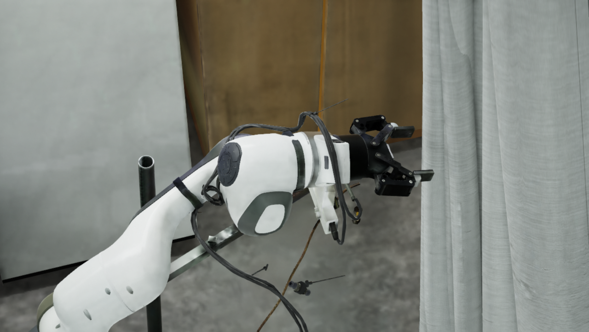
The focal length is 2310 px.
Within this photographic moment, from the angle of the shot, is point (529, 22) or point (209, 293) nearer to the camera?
point (529, 22)

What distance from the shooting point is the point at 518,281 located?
3.756 meters

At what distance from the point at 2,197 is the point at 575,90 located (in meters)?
2.086

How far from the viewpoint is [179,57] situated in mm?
4995

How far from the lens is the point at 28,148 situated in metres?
5.110

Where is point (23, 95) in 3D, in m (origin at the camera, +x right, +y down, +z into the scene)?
(-0.582, -0.151, 4.957)

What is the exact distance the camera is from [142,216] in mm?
3696

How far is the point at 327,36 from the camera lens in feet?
17.387

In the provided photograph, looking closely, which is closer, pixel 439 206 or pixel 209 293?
pixel 439 206

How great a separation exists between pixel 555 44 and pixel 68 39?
169.1cm

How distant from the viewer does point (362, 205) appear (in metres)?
5.700

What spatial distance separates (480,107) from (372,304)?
185.9cm

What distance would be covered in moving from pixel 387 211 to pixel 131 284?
6.920 ft

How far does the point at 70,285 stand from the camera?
3663 mm

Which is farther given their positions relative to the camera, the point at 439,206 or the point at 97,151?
the point at 97,151

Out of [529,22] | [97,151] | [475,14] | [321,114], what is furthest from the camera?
[321,114]

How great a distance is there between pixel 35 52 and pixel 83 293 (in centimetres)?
129.9

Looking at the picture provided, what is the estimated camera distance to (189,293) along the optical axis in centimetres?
556.8

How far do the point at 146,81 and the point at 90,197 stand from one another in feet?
1.355

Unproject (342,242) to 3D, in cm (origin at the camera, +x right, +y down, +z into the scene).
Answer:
(7.5, 12.0, 362.3)

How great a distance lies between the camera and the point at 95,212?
17.621 ft

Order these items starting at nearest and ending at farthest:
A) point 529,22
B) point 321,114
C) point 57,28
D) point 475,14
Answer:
1. point 529,22
2. point 475,14
3. point 57,28
4. point 321,114

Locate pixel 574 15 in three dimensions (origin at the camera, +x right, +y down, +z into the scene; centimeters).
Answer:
(40.9, -21.9, 336.7)
